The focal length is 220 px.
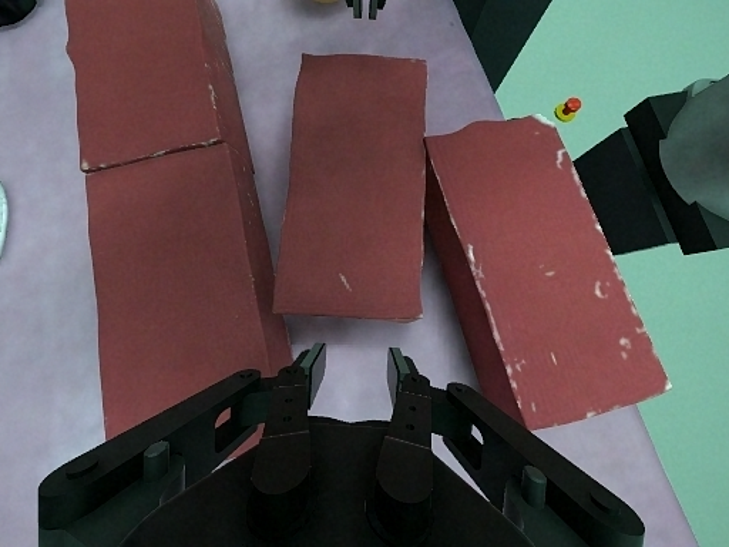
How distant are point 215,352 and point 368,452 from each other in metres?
0.144

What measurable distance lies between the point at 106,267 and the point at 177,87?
160 millimetres

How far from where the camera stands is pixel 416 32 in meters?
0.272

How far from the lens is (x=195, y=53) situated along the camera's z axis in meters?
0.197

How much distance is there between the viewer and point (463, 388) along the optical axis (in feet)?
0.315

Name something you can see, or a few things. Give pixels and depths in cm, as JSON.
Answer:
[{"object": "red brick", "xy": [345, 138], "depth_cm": 19.2}]

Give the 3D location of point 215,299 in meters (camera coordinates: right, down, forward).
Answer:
(-0.110, 0.020, 0.165)

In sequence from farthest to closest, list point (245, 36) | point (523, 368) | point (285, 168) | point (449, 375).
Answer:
point (245, 36)
point (285, 168)
point (449, 375)
point (523, 368)

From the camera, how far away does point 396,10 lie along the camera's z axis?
0.277 meters

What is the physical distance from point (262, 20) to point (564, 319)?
451mm

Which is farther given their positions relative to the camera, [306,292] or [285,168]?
[285,168]

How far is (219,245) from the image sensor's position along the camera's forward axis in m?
0.172

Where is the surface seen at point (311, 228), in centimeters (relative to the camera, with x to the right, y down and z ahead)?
(-4.3, -3.6, 17.9)

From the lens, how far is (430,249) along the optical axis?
8.98 inches

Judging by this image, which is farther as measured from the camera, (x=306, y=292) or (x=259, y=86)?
(x=259, y=86)

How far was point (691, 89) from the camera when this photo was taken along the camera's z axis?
236 mm

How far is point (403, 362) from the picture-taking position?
0.123 metres

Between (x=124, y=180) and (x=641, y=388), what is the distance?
16.58 inches
